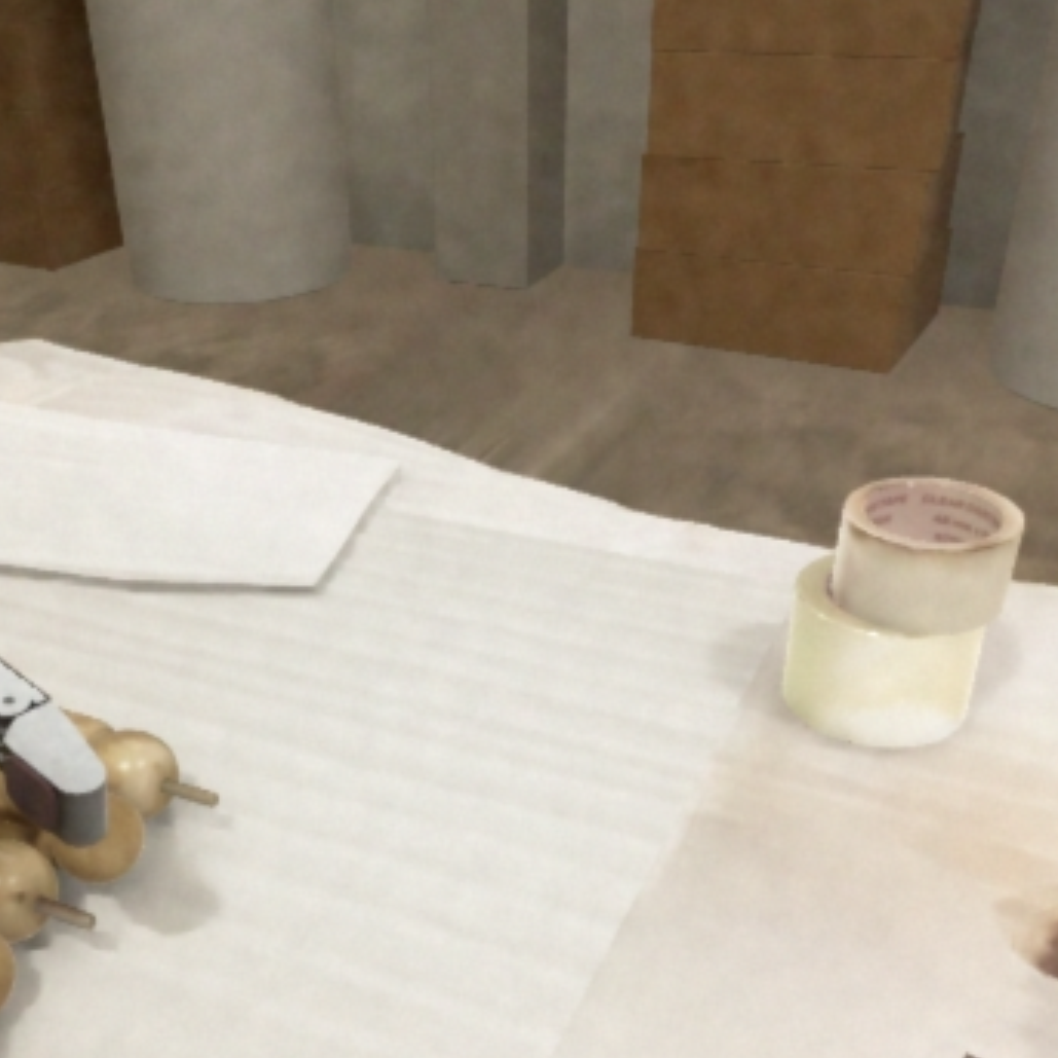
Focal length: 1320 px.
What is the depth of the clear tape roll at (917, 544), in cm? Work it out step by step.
Physical span ≈ 8.8 cm
Edge pixels: (839, 541), (1011, 570)
Apparent span = √((1011 − 839)² + (570 − 541)²) = 174 px
Distance from the camera = focal length × physical span / apparent span = 1320 × 8.8 / 174 = 66.8 cm
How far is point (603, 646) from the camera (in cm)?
83.5
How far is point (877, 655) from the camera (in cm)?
70.8
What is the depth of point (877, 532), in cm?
69.1
